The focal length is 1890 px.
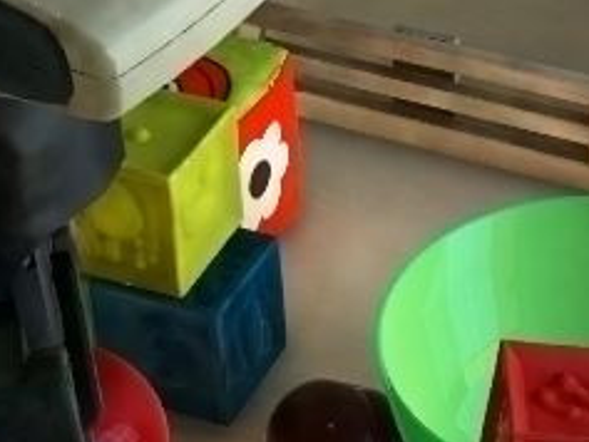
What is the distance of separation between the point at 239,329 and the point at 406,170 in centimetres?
16.5

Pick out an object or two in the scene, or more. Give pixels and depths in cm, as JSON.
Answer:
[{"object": "dark blue toy block", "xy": [227, 363], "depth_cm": 71.3}]

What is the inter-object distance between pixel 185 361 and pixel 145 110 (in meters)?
0.096

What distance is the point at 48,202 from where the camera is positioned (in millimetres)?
430

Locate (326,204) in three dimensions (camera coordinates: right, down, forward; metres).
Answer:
(0.014, -0.007, 0.833)

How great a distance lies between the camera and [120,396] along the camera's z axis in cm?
63.8

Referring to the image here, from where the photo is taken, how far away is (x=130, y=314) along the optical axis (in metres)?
0.711

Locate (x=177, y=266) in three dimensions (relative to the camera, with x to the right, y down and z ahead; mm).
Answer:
(-42, 17, 686)

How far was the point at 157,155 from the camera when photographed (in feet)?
2.244

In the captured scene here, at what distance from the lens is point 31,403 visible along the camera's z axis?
0.415 meters

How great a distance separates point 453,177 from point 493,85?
7.0 centimetres

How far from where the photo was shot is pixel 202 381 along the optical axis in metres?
0.715

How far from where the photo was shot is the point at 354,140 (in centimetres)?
87.2

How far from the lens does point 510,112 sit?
0.828 m
